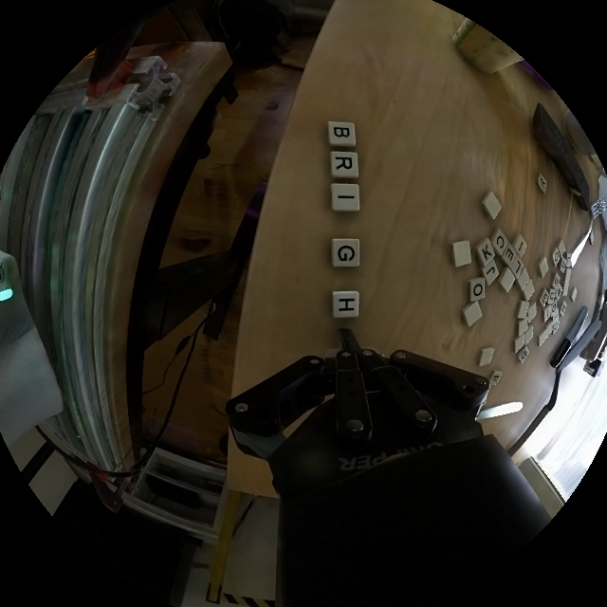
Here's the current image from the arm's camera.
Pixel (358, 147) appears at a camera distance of 13.1 centimetres.
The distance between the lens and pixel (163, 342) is 101.7 centimetres.
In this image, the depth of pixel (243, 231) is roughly 71.7 centimetres.
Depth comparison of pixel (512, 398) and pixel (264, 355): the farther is pixel (512, 398).
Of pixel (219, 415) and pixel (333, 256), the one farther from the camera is pixel (219, 415).
